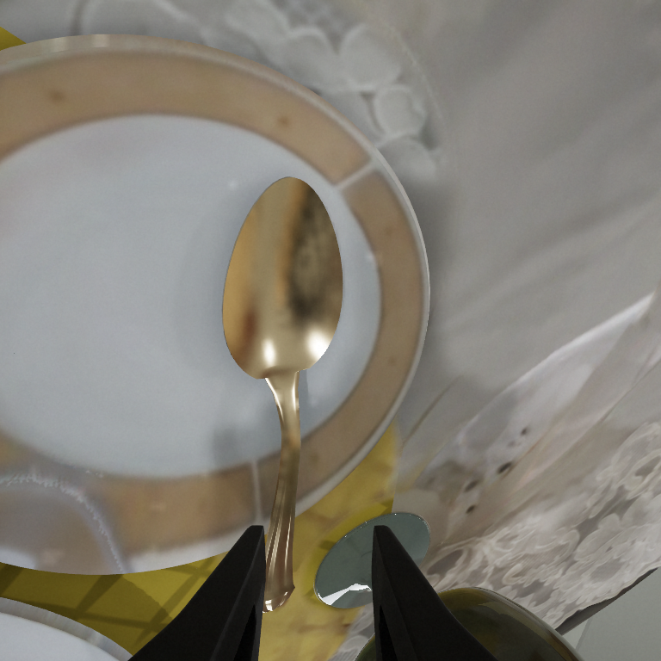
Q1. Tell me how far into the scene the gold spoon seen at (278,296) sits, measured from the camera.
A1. 5.2 inches

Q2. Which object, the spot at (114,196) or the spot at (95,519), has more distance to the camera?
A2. The spot at (95,519)

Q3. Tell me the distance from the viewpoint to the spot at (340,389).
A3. 6.1 inches

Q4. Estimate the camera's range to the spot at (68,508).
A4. 5.2 inches

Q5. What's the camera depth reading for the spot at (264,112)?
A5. 4.0 inches

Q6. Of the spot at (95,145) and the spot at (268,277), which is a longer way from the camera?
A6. The spot at (268,277)

